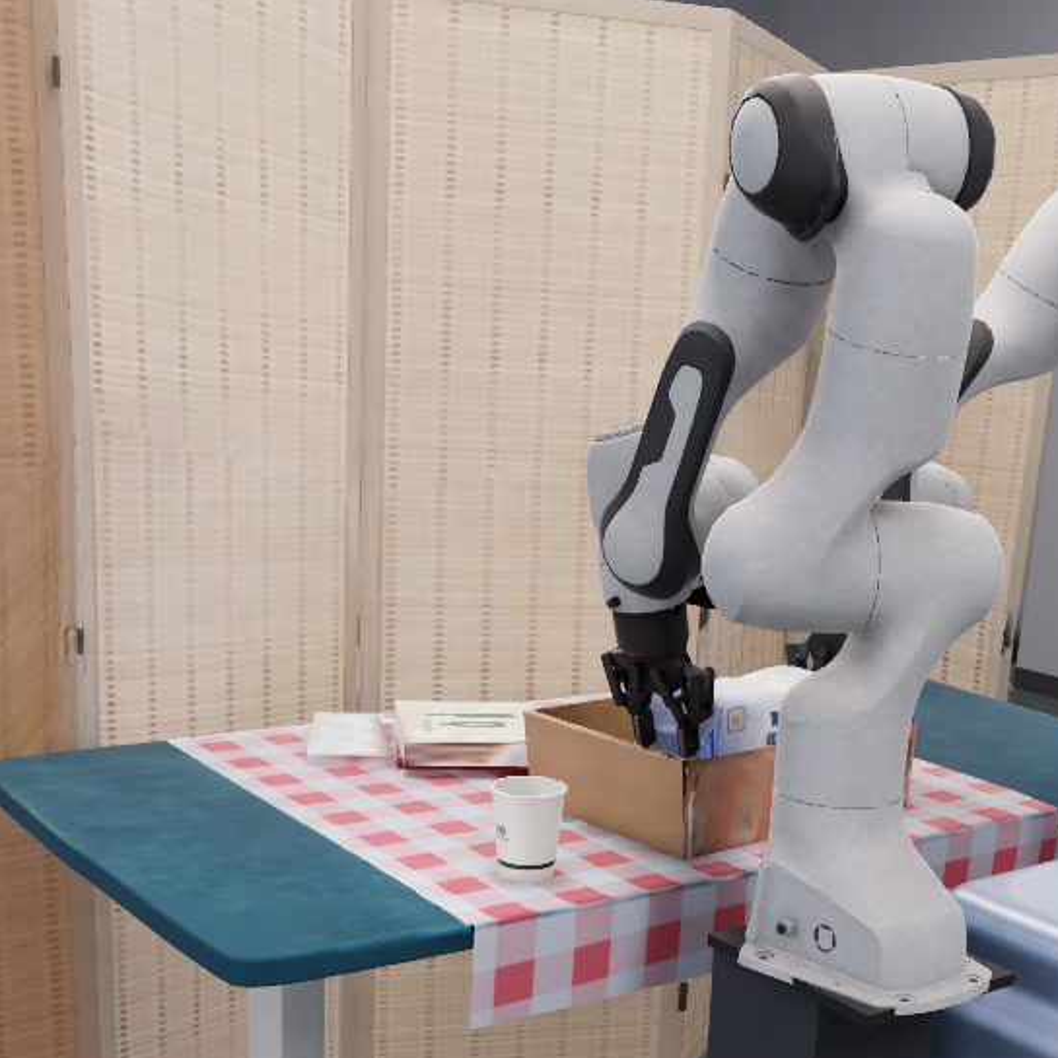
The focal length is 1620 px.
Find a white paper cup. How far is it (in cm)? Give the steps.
Pixel: (537, 796)
Opposite edges: (529, 775), (529, 880)
Size in pixels = 880 − 775 = 105 px
True size ≈ 10.6 cm
Distance from the camera = focal length × true size ÷ size in pixels = 1620 × 10.6 ÷ 105 = 163.5 cm
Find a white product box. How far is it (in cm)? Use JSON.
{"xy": [417, 736], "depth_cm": 187.3}
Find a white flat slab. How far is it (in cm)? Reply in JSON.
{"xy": [335, 734], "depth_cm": 196.8}
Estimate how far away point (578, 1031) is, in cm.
257.1
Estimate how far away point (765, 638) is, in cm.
283.7
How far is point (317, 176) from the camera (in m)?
2.11
